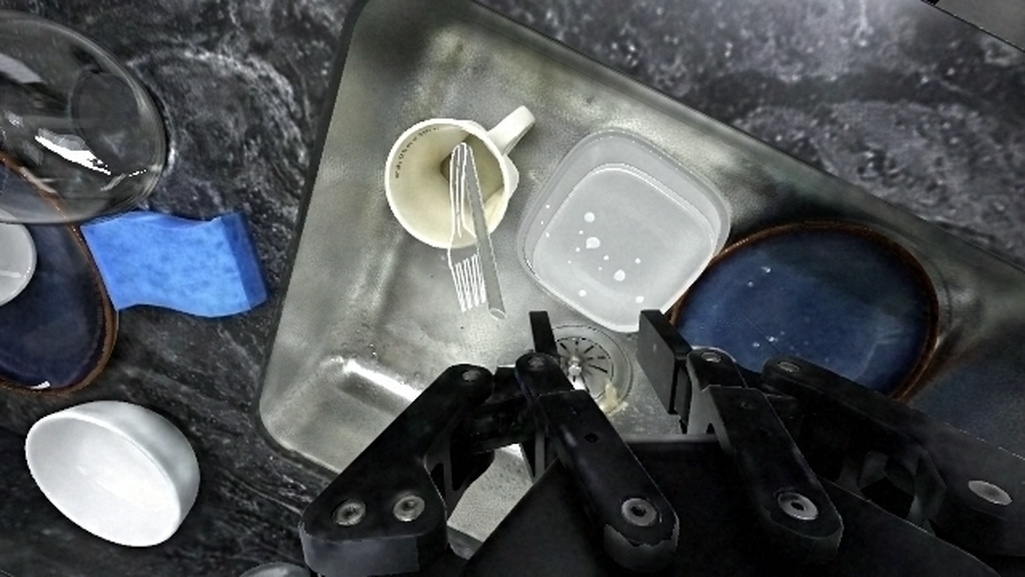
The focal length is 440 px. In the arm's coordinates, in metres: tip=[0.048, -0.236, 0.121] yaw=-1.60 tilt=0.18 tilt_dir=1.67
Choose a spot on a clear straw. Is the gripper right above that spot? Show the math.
Clear straw: pixel (473, 186)
Spot straight below the gripper: (588, 220)
Offset right in the image: about -0.093 m
Offset up in the image: about 0.028 m
Image right, in the arm's axes = (cos(yaw), sin(yaw)) = (cos(-1.60), sin(-1.60)) = (-0.029, -1.000)
Image up, in the arm's axes = (-sin(yaw), cos(yaw)) = (1.000, -0.029)
Move = offset right * image right + offset up * image up = -0.093 * (-0.029, -1.000) + 0.028 * (1.000, -0.029) = (0.031, 0.092) m
New position = tip + move = (0.048, -0.236) + (0.031, 0.092) = (0.079, -0.144) m
Distance to move = sqrt(0.031^2 + 0.092^2) = 0.097 m
Lined up (within 0.02 m)? 0.097 >= 0.02, so no
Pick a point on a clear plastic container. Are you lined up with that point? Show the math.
Clear plastic container: pixel (585, 231)
Spot straight below the gripper: (588, 220)
Offset right in the image: about -0.003 m
Offset up in the image: about -0.010 m
Image right, in the arm's axes = (cos(yaw), sin(yaw)) = (cos(-1.60), sin(-1.60)) = (-0.029, -1.000)
Image up, in the arm's axes = (-sin(yaw), cos(yaw)) = (1.000, -0.029)
Move = offset right * image right + offset up * image up = -0.003 * (-0.029, -1.000) + (-0.010) * (1.000, -0.029) = (-0.010, 0.003) m
New position = tip + move = (0.048, -0.236) + (-0.010, 0.003) = (0.038, -0.233) m
Distance to move = sqrt((-0.010)^2 + 0.003^2) = 0.010 m
Lined up (within 0.02 m)? 0.010 < 0.02, so yes
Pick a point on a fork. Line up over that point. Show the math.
Fork: pixel (460, 250)
Spot straight below the gripper: (588, 220)
Offset right in the image: about -0.093 m
Offset up in the image: about -0.012 m
Image right, in the arm's axes = (cos(yaw), sin(yaw)) = (cos(-1.60), sin(-1.60)) = (-0.029, -1.000)
Image up, in the arm's axes = (-sin(yaw), cos(yaw)) = (1.000, -0.029)
Move = offset right * image right + offset up * image up = -0.093 * (-0.029, -1.000) + (-0.012) * (1.000, -0.029) = (-0.009, 0.093) m
New position = tip + move = (0.048, -0.236) + (-0.009, 0.093) = (0.039, -0.143) m
Distance to move = sqrt((-0.009)^2 + 0.093^2) = 0.093 m
Lined up already (within 0.02 m)? 0.093 >= 0.02, so no
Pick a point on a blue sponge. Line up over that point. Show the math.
Blue sponge: pixel (160, 249)
Spot straight below the gripper: (588, 220)
Offset right in the image: about -0.295 m
Offset up in the image: about -0.004 m
Image right, in the arm's axes = (cos(yaw), sin(yaw)) = (cos(-1.60), sin(-1.60)) = (-0.029, -1.000)
Image up, in the arm's axes = (-sin(yaw), cos(yaw)) = (1.000, -0.029)
Move = offset right * image right + offset up * image up = -0.295 * (-0.029, -1.000) + (-0.004) * (1.000, -0.029) = (0.005, 0.295) m
New position = tip + move = (0.048, -0.236) + (0.005, 0.295) = (0.053, 0.059) m
Distance to move = sqrt(0.005^2 + 0.295^2) = 0.295 m
Lined up already (within 0.02 m)? 0.295 >= 0.02, so no
